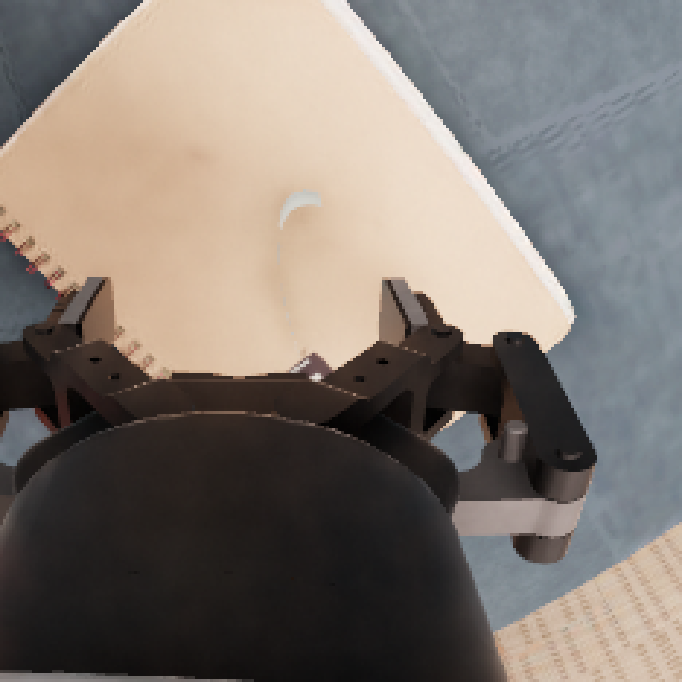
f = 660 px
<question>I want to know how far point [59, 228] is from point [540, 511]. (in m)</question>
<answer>0.195 metres.</answer>
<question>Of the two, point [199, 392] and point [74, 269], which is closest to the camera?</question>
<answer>Point [199, 392].</answer>
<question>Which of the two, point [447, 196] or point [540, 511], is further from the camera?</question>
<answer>Point [447, 196].</answer>
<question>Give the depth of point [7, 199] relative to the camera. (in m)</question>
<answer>0.222 metres.</answer>
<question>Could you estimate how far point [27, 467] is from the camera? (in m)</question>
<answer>0.110 metres.</answer>
